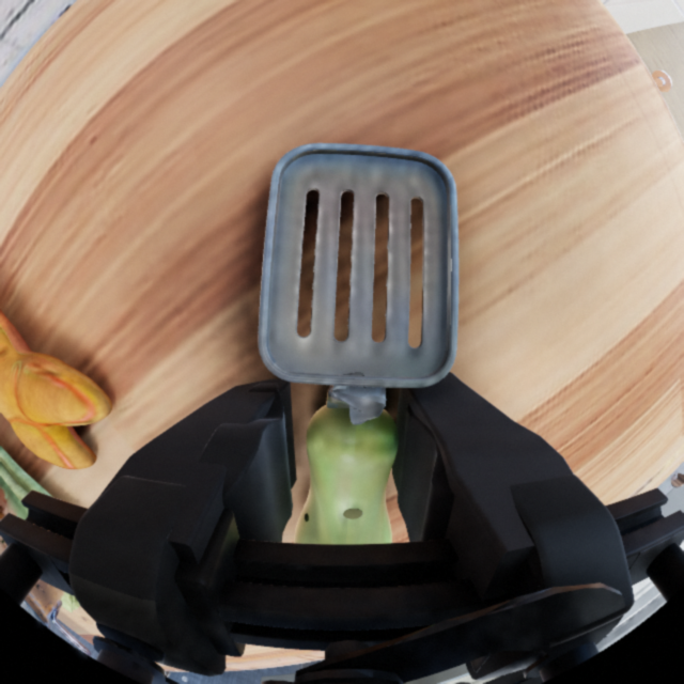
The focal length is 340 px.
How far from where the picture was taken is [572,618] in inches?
0.64

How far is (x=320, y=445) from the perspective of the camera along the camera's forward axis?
60 mm

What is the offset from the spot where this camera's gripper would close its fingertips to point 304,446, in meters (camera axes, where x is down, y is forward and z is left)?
(0.004, 0.004, 0.009)

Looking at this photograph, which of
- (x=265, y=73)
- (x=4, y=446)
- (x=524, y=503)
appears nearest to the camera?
(x=524, y=503)

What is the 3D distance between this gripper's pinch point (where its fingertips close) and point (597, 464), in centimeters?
8.0

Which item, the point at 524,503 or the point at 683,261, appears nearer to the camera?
the point at 524,503

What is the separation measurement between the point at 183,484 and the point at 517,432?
0.142 feet

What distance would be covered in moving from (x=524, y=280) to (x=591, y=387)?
1.46 inches

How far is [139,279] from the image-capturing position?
65mm

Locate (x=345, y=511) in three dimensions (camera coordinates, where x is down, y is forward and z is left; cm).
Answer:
(3.3, 6.2, -0.1)

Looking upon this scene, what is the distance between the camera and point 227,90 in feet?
0.180

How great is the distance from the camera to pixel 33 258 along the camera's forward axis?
0.063 meters

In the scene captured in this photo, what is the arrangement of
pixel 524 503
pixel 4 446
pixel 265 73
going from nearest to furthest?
pixel 524 503
pixel 265 73
pixel 4 446

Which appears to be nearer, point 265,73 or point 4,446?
point 265,73

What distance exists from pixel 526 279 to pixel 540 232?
0.036 ft

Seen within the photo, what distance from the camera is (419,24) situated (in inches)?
1.97

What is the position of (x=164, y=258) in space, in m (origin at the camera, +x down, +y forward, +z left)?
(-0.018, 0.064, 0.038)

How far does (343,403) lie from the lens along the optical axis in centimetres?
6.1

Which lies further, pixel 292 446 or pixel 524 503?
pixel 292 446

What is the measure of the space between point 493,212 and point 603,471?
87 millimetres

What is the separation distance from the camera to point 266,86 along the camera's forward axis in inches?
2.16

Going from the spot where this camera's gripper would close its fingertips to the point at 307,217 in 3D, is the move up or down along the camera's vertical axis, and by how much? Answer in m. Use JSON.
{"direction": "up", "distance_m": 0.044}

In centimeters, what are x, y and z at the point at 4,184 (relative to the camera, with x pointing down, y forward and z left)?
(-4.5, 5.6, 9.6)

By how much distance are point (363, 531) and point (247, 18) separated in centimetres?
11.3

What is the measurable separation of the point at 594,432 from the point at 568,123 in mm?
81

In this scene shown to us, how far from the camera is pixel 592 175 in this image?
0.059 meters

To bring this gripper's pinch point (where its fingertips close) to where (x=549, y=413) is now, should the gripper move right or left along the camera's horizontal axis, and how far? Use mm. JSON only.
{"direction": "right", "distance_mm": 52}
